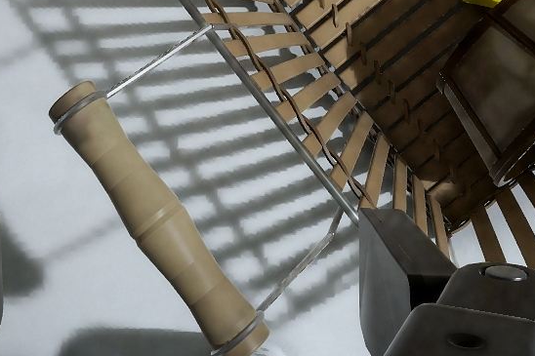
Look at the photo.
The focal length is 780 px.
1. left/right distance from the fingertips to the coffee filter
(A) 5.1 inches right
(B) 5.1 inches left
A
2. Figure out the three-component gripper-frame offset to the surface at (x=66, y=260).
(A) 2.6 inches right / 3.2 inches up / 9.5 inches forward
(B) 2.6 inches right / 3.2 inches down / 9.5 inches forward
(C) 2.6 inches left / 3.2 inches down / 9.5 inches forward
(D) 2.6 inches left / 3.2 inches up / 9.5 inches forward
C
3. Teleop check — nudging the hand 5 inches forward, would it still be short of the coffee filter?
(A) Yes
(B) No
A
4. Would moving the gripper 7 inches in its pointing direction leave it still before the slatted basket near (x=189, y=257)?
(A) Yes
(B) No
B
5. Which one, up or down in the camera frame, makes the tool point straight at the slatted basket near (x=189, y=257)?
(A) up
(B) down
B
